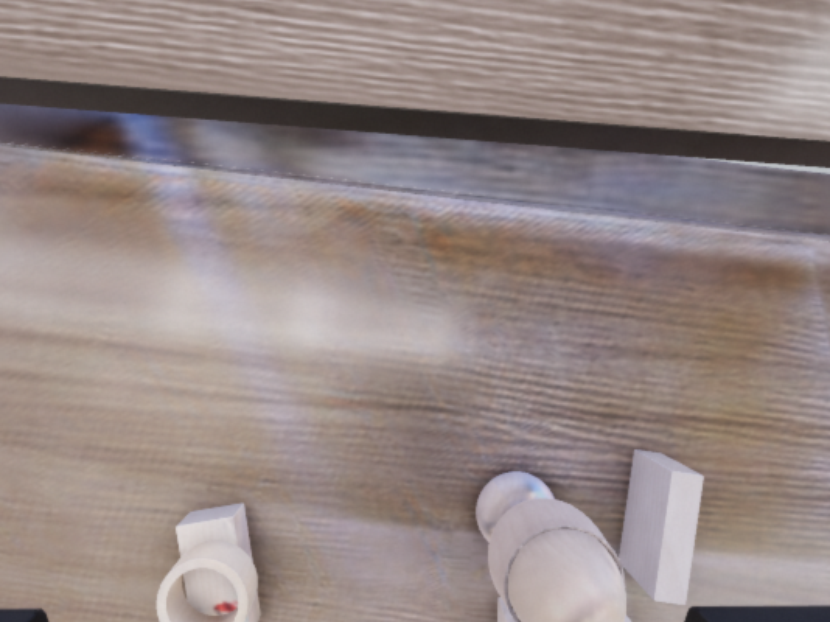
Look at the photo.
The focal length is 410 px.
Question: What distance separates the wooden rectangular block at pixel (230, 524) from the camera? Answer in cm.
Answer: Roughly 20.1cm

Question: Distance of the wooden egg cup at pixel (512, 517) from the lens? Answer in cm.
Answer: Roughly 17.2cm

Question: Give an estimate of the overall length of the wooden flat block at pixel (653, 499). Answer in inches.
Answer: Roughly 2.5in

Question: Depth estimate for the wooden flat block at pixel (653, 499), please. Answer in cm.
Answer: Roughly 19.7cm

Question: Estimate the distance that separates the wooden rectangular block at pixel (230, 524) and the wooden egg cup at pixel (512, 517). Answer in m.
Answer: Roughly 0.134m

